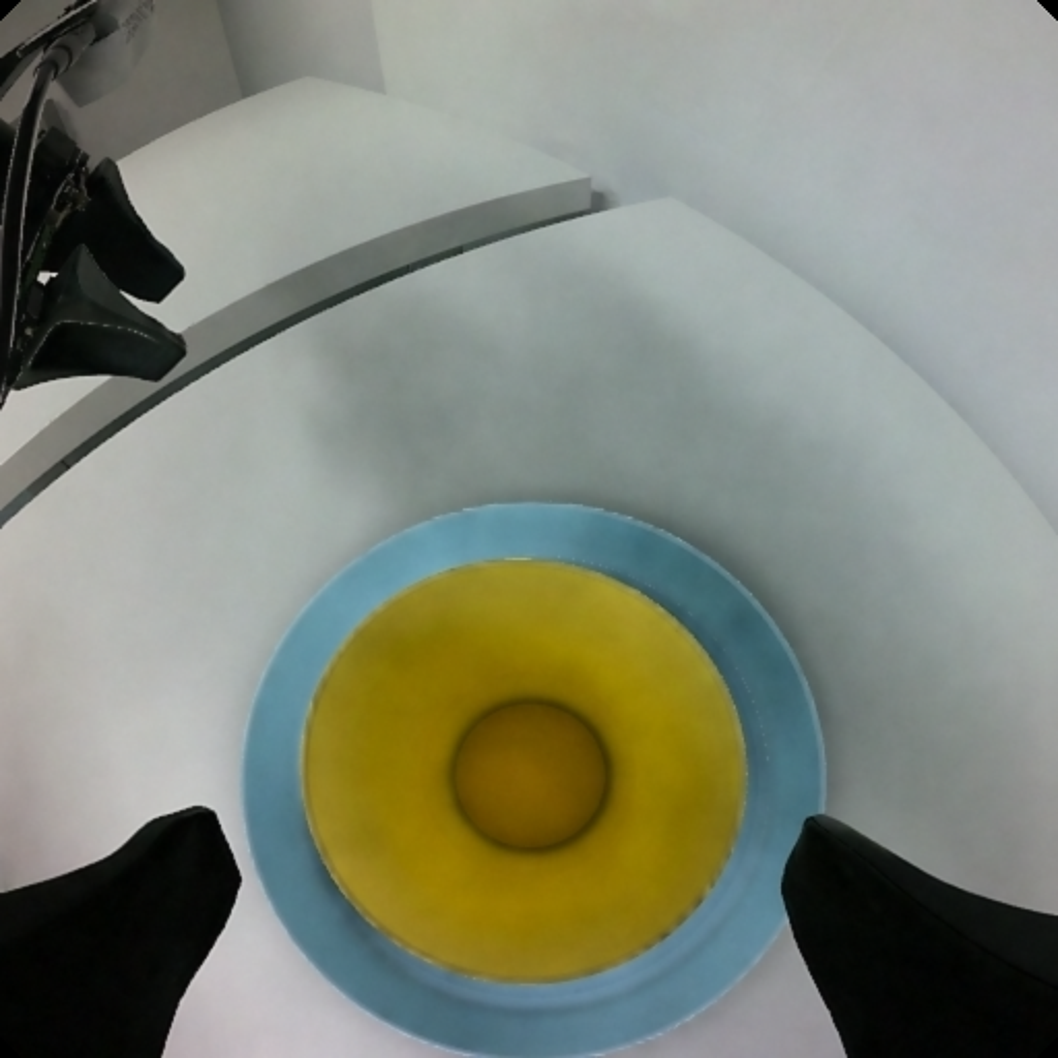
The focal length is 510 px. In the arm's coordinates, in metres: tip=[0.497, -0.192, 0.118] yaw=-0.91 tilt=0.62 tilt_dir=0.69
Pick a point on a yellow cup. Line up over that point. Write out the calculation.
Yellow cup: pixel (482, 763)
Going straight down, the gripper lands at: (523, 837)
Gap right in the image ≈ -0.013 m
Gap up in the image ≈ 0.024 m
Image right, in the arm's axes = (cos(yaw), sin(yaw)) = (cos(-0.91), sin(-0.91)) = (0.614, -0.790)
Image up, in the arm's axes = (-sin(yaw), cos(yaw)) = (0.790, 0.614)
Move = gap right × image right + gap up × image up = -0.013 × (0.614, -0.790) + 0.024 × (0.790, 0.614) = (0.011, 0.025) m
Target = tip + move = (0.497, -0.192) + (0.011, 0.025) = (0.508, -0.167) m
Distance to move = √(0.011² + 0.025²) = 0.027 m
Lined up before moving (within 0.02 m)? 0.027 ≥ 0.02, so no
